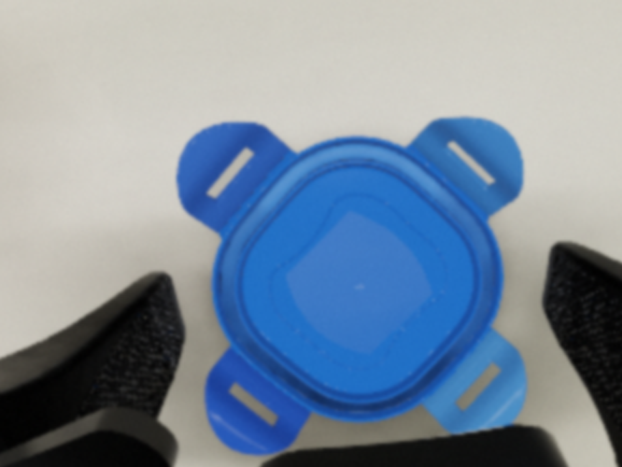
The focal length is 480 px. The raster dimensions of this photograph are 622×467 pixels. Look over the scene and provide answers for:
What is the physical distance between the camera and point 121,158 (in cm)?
14.6

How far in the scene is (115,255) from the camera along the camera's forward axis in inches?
5.87

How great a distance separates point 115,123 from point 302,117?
2.46 inches

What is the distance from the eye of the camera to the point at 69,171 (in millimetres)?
147

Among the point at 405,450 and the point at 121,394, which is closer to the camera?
the point at 405,450

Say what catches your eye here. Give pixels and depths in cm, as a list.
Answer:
- blue lid (403, 272): 14.1 cm

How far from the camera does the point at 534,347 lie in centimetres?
14.5

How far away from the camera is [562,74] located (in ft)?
0.449

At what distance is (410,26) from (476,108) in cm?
3.4

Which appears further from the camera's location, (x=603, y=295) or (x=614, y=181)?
(x=614, y=181)

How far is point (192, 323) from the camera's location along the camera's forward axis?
150 millimetres

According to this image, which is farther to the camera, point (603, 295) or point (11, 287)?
point (11, 287)

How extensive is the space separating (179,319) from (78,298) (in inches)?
2.06

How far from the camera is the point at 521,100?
0.138 meters

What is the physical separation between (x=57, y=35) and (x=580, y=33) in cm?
18.5

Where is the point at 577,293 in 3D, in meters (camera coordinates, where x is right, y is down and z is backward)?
(0.062, 0.015, -0.099)

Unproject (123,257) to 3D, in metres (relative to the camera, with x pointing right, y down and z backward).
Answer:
(-0.062, 0.008, -0.149)

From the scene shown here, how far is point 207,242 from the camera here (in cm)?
14.7
